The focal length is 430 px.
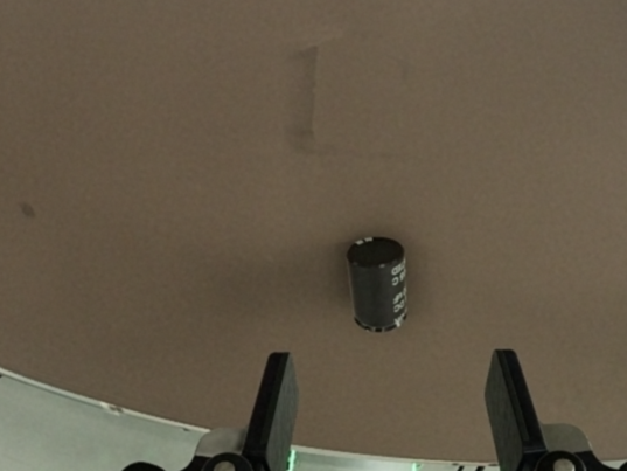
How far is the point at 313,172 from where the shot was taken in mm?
219

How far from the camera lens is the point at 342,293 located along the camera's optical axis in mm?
254

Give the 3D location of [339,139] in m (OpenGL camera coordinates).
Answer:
(0.012, 0.047, -0.208)

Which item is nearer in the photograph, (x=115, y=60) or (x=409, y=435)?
(x=115, y=60)

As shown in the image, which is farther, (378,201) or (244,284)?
(244,284)

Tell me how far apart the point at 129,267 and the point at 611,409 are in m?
0.40

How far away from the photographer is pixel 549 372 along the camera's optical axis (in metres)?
0.26

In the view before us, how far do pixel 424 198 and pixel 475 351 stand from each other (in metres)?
0.12

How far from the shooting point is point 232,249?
9.86 inches

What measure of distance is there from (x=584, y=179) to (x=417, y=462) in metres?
0.29

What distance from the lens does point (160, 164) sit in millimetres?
230

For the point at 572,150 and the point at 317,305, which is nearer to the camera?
the point at 572,150

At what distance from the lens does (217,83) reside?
203mm

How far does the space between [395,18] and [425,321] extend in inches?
6.96

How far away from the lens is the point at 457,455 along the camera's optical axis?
326 mm

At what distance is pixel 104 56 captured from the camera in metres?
0.20

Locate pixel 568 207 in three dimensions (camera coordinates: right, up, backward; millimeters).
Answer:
(138, 17, -204)

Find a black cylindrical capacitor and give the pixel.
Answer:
[376,302]
